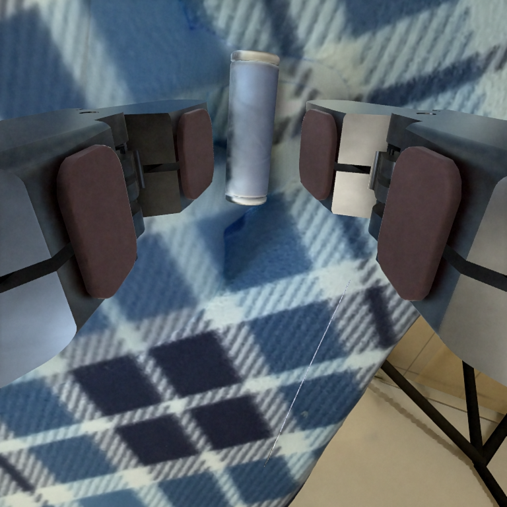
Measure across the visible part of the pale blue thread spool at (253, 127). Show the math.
Real span ~ 2.0 cm
Edges: (227, 125), (273, 129)
Span in pixels = sqrt((273 - 227)**2 + (129 - 125)**2) = 46 px
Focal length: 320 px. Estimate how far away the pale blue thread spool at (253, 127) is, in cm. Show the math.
Distance from the camera = focal length * real span / span in pixels = 320 * 2.0 / 46 = 13.9 cm
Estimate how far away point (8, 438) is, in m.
0.240
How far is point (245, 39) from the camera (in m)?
0.145
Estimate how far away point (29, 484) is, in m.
0.260
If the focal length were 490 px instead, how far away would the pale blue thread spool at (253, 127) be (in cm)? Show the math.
Distance from the camera = focal length * real span / span in pixels = 490 * 2.0 / 46 = 21.3 cm
